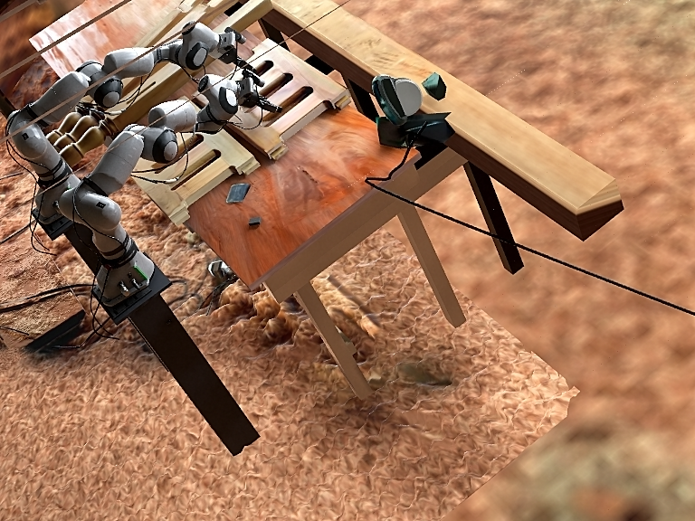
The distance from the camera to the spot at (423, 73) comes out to 15.1 ft.
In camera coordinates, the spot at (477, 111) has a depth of 14.3 ft.
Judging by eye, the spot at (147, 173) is 15.7 ft from the camera.
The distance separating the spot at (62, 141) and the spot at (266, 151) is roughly 3.2 ft.
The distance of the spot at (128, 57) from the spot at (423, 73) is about 3.6 ft.
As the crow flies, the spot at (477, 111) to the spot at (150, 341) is 4.6 ft.
